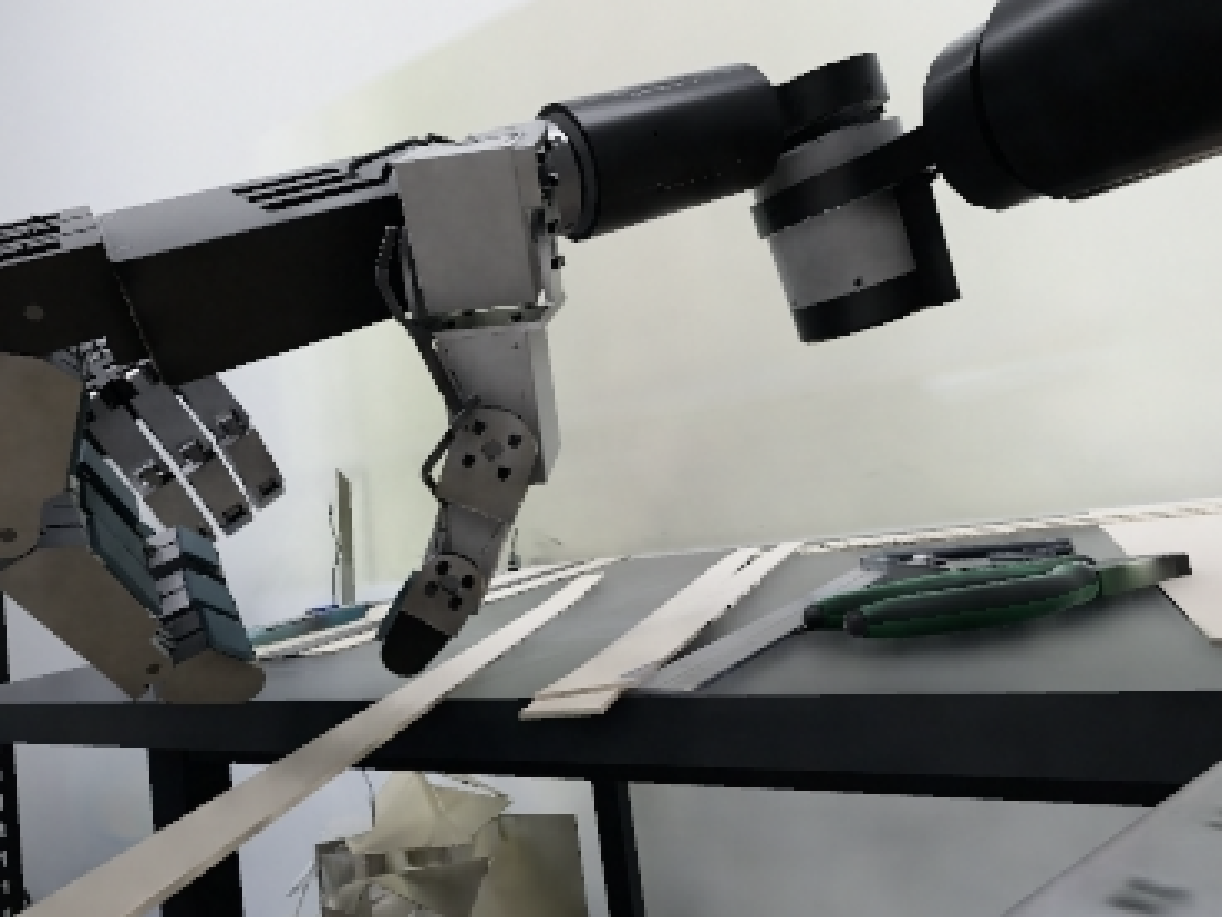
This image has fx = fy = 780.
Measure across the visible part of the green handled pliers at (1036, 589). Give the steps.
Actual size ~ 17.0 cm
Edges: (803, 624), (1191, 567)
Size in the image = sqrt((1191 - 803)**2 + (624 - 567)**2) = 392 px
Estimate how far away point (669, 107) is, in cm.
28.5
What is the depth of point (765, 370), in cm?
100.5
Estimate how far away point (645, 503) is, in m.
1.08
